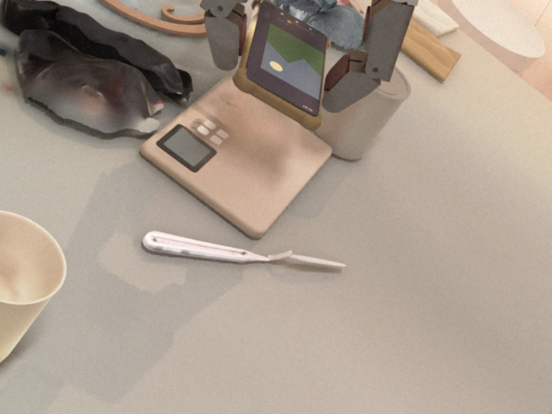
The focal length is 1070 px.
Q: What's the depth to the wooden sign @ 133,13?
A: 1021 millimeters
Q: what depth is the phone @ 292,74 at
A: 896 millimeters
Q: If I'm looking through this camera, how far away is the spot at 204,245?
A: 840 millimeters
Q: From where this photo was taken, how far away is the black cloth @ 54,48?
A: 902 millimeters
